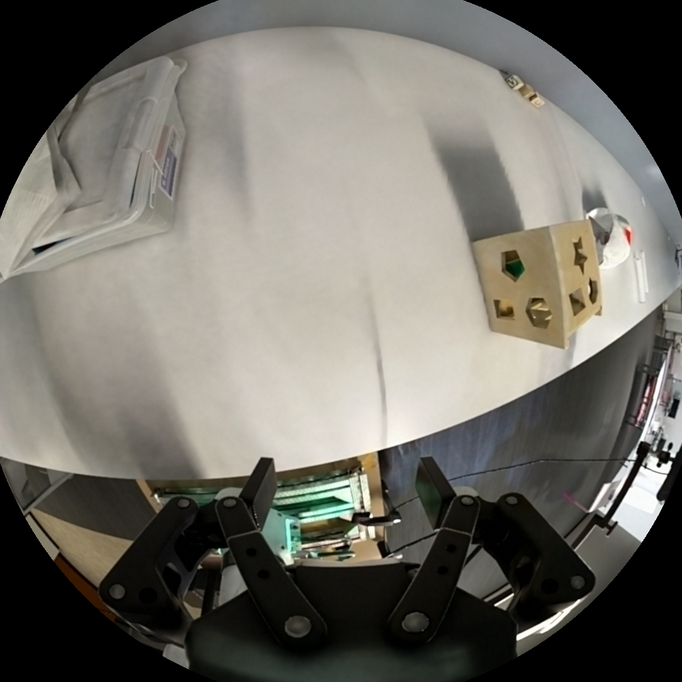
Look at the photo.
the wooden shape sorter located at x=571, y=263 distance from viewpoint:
0.189 metres.
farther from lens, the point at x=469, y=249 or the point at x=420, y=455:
The point at x=420, y=455.
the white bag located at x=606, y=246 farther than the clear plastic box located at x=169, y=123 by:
0.168 metres.
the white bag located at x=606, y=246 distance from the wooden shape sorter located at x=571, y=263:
0.415 metres.
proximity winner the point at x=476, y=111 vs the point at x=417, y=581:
The point at x=417, y=581.
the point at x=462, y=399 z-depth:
0.353 metres.
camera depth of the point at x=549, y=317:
0.269 metres.
